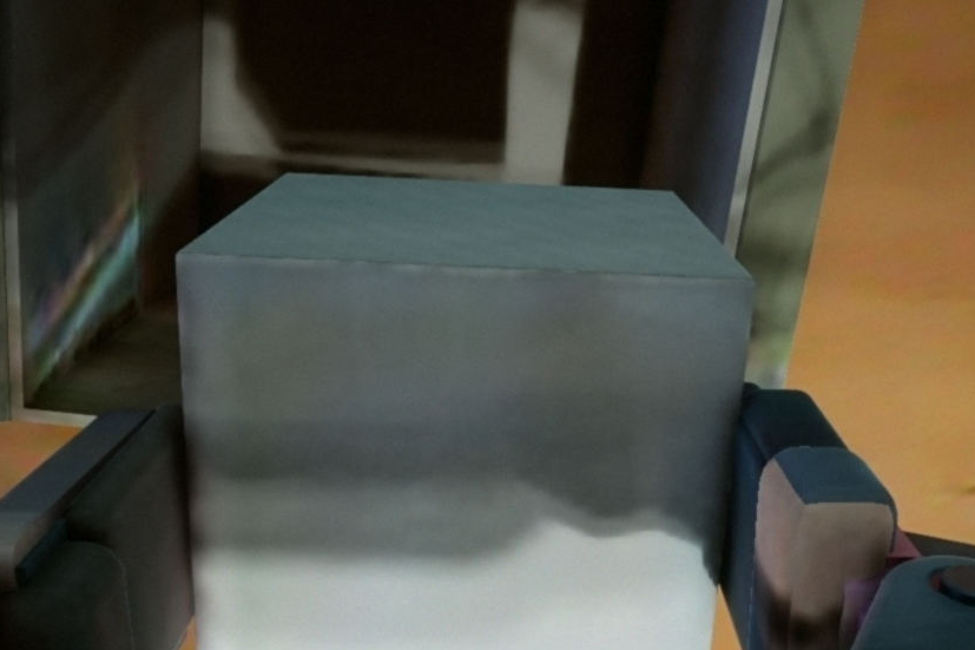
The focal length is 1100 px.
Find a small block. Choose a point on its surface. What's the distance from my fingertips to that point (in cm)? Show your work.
Where the fingertips would meet: at (461, 479), depth ≈ 13.3 cm
Small block: at (514, 529), depth ≈ 12.0 cm
Forward = object depth - fingertip depth = 12.0 - 13.3 = -1.3 cm
Right of the fingertips ≈ 0.6 cm
Down from the fingertips ≈ 0.4 cm
Total distance = sqrt(forward^2 + right^2 + down^2) = sqrt((-1.3)^2 + 0.6^2 + 0.4^2) = 1.5 cm
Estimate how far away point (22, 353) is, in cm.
20.0
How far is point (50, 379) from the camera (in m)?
0.21
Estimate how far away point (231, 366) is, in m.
0.11
